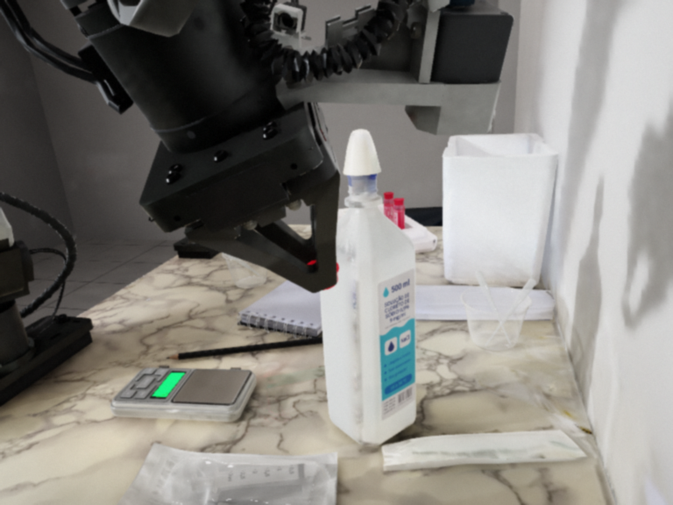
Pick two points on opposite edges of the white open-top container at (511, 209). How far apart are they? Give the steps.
Actual span ≈ 12.9 cm
Edges: (442, 209), (550, 209)
Apparent span = 550 − 442 = 108 px
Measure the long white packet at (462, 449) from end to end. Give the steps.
Actual span ≈ 14.4 cm
Edges: (383, 454), (575, 444)
Apparent span = √((575 − 383)² + (454 − 444)²) = 192 px
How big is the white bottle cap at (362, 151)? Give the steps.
Actual span ≈ 3.1 cm
Edges: (362, 129), (362, 175)
Apparent span = 175 − 129 = 46 px
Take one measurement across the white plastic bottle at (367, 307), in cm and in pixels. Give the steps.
Actual span ≈ 20.5 cm
Edges: (366, 175), (369, 446)
Apparent span = √((369 − 366)² + (446 − 175)²) = 271 px
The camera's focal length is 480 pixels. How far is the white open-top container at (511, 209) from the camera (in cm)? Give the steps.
Depth = focal length × actual span / apparent span = 480 × 12.9 / 108 = 57.3 cm
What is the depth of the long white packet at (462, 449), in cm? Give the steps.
Depth = focal length × actual span / apparent span = 480 × 14.4 / 192 = 36.0 cm
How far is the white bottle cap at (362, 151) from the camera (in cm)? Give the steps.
Depth = focal length × actual span / apparent span = 480 × 3.1 / 46 = 32.3 cm
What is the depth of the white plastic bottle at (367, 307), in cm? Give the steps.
Depth = focal length × actual span / apparent span = 480 × 20.5 / 271 = 36.3 cm
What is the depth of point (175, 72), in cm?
16.0
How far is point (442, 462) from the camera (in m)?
0.353
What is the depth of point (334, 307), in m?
0.352
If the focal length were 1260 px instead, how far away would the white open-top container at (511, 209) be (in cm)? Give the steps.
Depth = focal length × actual span / apparent span = 1260 × 12.9 / 108 = 150.5 cm
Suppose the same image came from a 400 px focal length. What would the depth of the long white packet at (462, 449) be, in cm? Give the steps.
Depth = focal length × actual span / apparent span = 400 × 14.4 / 192 = 30.0 cm
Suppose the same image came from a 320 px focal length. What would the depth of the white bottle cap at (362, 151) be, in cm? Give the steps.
Depth = focal length × actual span / apparent span = 320 × 3.1 / 46 = 21.6 cm
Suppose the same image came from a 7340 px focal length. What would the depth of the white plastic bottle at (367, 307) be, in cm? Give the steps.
Depth = focal length × actual span / apparent span = 7340 × 20.5 / 271 = 555.2 cm
